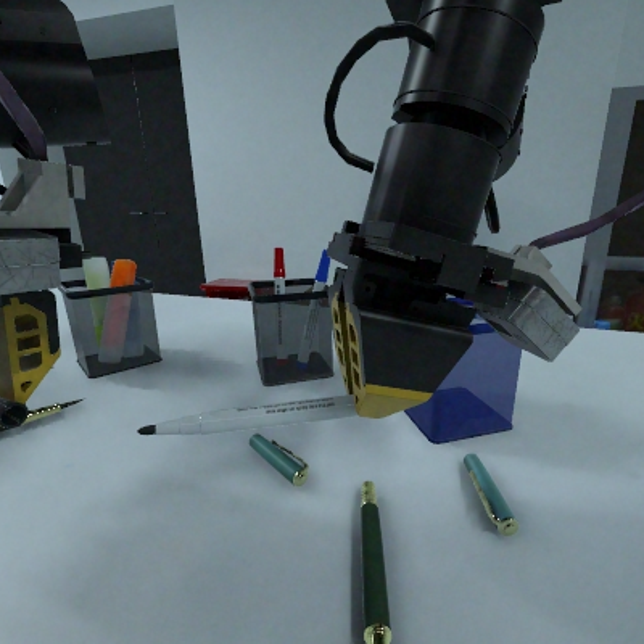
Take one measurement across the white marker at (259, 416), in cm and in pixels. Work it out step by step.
Physical size ≈ 10.7 cm
Opposite edges: (137, 431), (354, 405)
Size in the image = sqrt((354 - 137)^2 + (431 - 405)^2) = 219 px
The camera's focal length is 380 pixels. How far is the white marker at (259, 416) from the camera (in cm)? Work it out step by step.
Depth = focal length * physical size / size in the image = 380 * 10.7 / 219 = 18.6 cm
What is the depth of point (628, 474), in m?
0.265
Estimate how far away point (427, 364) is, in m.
0.177
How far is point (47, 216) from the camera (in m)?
0.171
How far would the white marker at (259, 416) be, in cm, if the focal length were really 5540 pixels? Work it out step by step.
Depth = focal length * physical size / size in the image = 5540 * 10.7 / 219 = 270.7 cm
